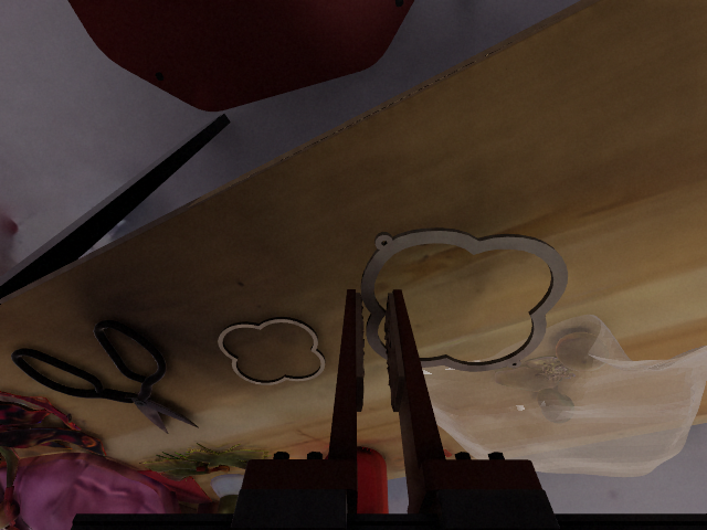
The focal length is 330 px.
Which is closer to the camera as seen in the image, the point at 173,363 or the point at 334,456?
the point at 334,456

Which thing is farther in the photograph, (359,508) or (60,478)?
(60,478)

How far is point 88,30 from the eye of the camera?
1.690 feet

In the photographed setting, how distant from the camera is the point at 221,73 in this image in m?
0.552

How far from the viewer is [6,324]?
229mm

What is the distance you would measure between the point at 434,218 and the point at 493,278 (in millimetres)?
62

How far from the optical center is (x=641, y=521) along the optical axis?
0.231 ft

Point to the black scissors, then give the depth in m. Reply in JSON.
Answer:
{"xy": [147, 402], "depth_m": 0.278}

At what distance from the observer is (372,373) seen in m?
0.267

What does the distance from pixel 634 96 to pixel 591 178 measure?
0.037m

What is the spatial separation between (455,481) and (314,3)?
2.037 ft

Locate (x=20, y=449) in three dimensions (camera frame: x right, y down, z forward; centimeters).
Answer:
(-35.8, 19.9, 35.0)

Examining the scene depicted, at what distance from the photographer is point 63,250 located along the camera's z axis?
0.357 m

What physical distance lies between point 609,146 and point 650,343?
17.9cm

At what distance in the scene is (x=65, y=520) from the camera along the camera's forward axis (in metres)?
0.317

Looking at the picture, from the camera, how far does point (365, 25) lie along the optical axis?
513 mm

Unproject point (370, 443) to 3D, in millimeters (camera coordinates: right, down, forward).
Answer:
(18, 188, 344)

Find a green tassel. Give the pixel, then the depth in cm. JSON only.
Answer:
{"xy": [227, 456], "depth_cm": 35.0}

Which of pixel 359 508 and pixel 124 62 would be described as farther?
pixel 124 62
